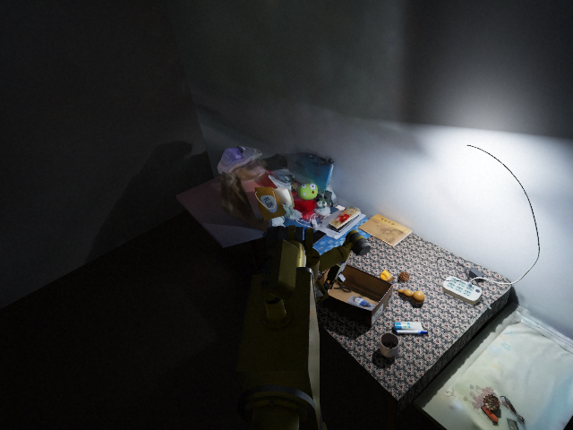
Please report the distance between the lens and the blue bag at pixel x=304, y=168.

2.76 m.

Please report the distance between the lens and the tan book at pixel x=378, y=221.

2.37 m.

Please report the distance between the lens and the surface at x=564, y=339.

1.74 m.

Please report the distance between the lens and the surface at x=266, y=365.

0.88 m.

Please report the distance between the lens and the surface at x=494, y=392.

1.62 m.

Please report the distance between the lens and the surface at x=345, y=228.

2.38 m.

